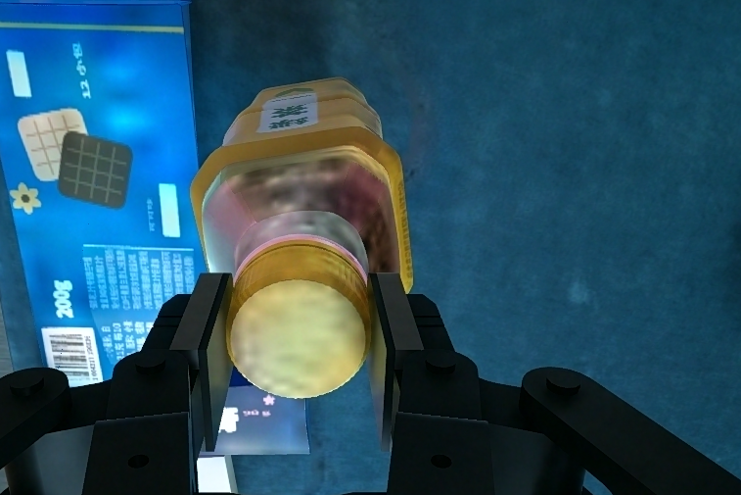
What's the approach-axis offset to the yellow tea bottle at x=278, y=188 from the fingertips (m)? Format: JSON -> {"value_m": 0.032}
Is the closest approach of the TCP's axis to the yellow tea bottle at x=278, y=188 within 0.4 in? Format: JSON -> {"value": false}
